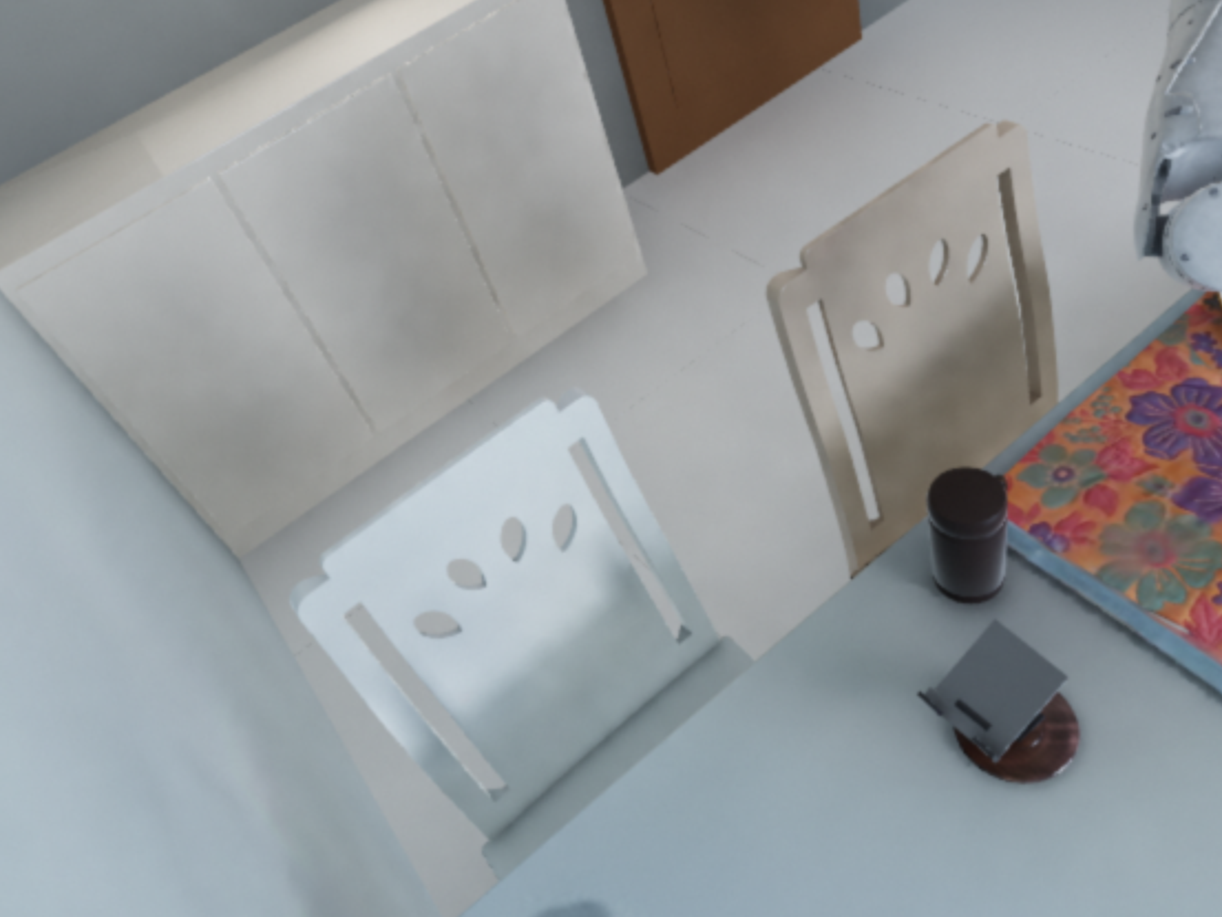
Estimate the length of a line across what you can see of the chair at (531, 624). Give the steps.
Real size ≈ 37.6 cm
Endpoints: (389, 733), (660, 527)
Size in pixels = sqrt((660 - 389)^2 + (733 - 527)^2) = 340 px
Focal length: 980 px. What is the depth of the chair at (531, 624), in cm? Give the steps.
Depth = focal length * real size / size in pixels = 980 * 37.6 / 340 = 108.4 cm
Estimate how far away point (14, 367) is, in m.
1.42
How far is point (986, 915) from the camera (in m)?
0.74
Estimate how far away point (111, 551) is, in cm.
121.6
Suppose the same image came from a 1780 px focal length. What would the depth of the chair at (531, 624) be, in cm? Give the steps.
Depth = focal length * real size / size in pixels = 1780 * 37.6 / 340 = 196.8 cm
